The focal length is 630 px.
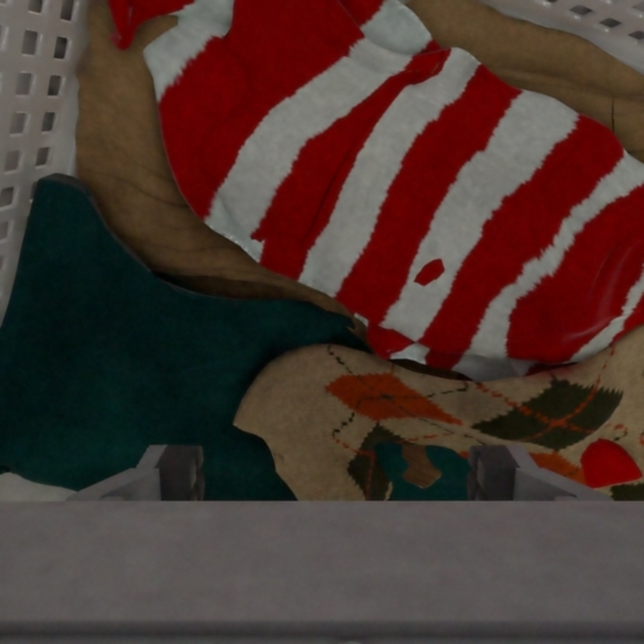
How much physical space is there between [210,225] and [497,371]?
108 millimetres

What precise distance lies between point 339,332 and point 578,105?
0.321 ft

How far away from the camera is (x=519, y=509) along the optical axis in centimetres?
12.9

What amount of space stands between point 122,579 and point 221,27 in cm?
13.3

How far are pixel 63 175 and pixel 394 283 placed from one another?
9.7 centimetres

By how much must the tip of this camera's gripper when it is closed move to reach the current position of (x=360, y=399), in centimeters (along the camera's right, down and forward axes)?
(0.8, -1.8, 1.5)

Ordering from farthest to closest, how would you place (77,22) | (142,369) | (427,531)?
(142,369) → (77,22) → (427,531)

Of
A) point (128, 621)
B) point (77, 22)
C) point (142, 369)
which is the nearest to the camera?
point (128, 621)

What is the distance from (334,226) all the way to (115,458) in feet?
0.35

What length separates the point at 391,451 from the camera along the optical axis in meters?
0.23

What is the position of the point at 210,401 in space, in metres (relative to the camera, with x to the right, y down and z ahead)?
(-0.037, 0.026, 0.207)

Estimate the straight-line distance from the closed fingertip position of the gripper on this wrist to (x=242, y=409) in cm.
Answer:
3.4

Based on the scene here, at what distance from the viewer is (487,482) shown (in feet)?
0.55

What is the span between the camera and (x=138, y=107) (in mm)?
163

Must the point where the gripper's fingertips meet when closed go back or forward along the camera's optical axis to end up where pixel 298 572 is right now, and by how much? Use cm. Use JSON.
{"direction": "back", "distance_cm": 7.7}

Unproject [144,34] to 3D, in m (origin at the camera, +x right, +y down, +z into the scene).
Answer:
(-0.045, -0.073, 0.159)

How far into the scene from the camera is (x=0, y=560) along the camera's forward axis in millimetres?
112

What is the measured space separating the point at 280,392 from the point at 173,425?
0.128 feet

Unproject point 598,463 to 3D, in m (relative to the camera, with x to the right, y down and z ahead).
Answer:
(0.097, 0.050, 0.220)

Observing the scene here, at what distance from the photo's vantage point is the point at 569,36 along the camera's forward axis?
0.18 m

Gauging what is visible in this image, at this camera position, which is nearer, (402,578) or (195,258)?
(402,578)

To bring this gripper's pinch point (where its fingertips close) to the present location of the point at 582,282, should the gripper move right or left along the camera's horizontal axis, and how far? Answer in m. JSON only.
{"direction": "right", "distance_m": 0.069}

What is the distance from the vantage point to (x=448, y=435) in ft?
0.72

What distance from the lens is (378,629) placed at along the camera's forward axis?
0.322ft

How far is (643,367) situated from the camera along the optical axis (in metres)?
0.22

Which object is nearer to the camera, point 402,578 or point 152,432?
point 402,578

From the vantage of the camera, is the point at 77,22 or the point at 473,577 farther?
the point at 77,22
